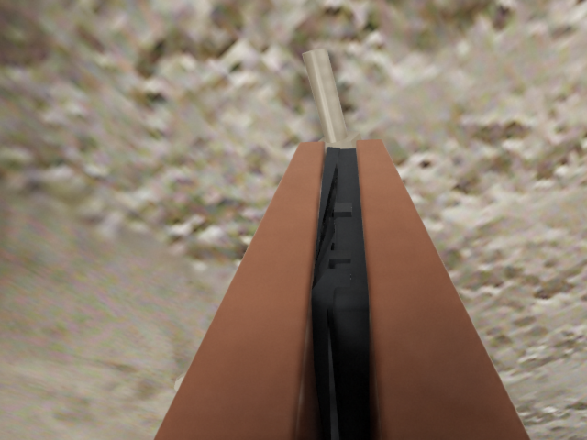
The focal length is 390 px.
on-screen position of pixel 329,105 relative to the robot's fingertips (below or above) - above
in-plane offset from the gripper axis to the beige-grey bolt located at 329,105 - left by 0.3 centimetres, up by 1.0 centimetres
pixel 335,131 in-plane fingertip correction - left by 0.2 centimetres, up by 0.4 centimetres
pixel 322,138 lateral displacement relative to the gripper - left by 0.5 centimetres
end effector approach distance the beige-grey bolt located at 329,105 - 3.5 centimetres
